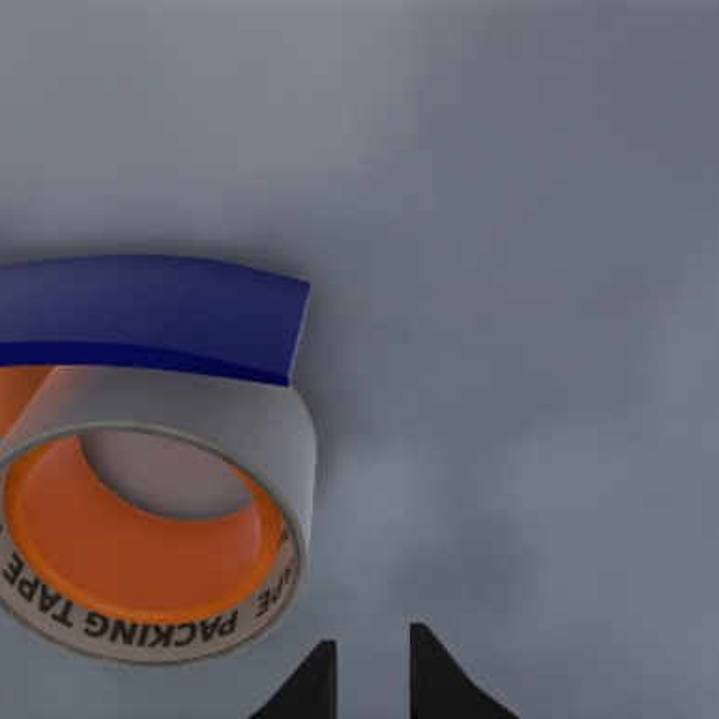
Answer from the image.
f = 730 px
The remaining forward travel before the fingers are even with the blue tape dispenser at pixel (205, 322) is 0.04 meters.
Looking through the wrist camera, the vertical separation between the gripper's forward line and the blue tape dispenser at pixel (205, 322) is 0.06 meters up.
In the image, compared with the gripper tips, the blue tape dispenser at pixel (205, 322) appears higher.
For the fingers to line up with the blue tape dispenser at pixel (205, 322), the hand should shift 0.04 meters left.
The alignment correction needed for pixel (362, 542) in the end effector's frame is 0.01 meters left and 0.03 meters down.
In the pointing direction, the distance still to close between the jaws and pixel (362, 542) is 0.10 meters.
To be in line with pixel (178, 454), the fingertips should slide 0.06 meters left.
